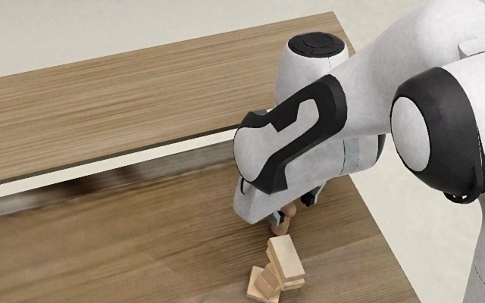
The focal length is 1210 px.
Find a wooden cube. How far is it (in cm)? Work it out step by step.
Location: (268, 272)
Edge pixels: (265, 267), (275, 290)
Span in pixels = √((275 - 265)² + (290 - 267)²) = 25 px
Real span ≈ 3.5 cm
Depth = focal length · real span / span in pixels = 1210 · 3.5 / 25 = 169.4 cm
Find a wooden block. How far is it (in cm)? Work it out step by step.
Location: (286, 257)
Edge pixels: (277, 236), (294, 280)
Span in pixels = √((294 - 277)² + (280 - 236)²) = 47 px
Real span ≈ 6.3 cm
Depth = focal length · real span / span in pixels = 1210 · 6.3 / 47 = 162.2 cm
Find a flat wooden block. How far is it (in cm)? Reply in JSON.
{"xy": [291, 284], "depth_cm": 157.8}
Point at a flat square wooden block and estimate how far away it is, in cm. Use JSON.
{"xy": [252, 291], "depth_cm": 164.3}
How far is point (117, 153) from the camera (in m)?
1.57
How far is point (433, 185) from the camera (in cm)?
106.3
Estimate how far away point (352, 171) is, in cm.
145.1
